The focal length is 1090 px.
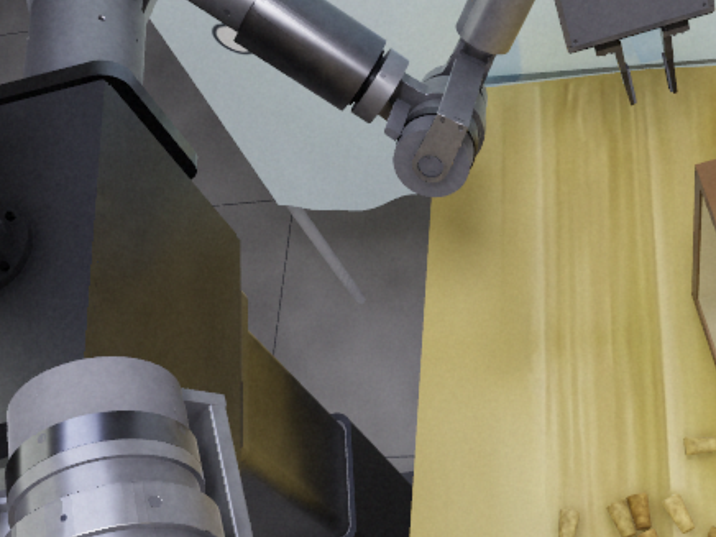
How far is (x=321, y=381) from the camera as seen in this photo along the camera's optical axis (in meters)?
2.191

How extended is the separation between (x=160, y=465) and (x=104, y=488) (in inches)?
1.12

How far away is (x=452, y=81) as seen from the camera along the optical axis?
1047 millimetres

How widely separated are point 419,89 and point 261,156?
707 millimetres

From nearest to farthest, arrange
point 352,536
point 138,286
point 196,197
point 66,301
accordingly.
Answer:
point 66,301 → point 138,286 → point 196,197 → point 352,536

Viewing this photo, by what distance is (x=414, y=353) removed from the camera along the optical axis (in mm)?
2154

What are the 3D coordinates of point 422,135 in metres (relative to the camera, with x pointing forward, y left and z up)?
(1.014, -0.061, 0.124)

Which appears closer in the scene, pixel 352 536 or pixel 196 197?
pixel 196 197

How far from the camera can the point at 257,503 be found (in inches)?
43.69

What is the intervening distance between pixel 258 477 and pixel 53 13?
0.459 metres

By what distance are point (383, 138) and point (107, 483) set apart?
4.209 ft

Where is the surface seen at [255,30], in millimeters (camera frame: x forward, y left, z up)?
(1025, 95, 221)

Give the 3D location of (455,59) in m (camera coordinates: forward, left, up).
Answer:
(1.086, -0.098, 0.208)

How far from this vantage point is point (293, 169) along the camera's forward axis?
5.717 feet

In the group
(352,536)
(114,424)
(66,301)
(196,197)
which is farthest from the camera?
(352,536)

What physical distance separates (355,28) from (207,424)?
0.621 meters

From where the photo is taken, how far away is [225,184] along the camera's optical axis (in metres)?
2.506

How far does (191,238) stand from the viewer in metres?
0.945

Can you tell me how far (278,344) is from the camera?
2264mm

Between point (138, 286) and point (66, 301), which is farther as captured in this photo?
point (138, 286)

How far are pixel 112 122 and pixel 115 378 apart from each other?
0.430 meters

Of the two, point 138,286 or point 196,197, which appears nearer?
point 138,286

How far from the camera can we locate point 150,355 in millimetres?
825
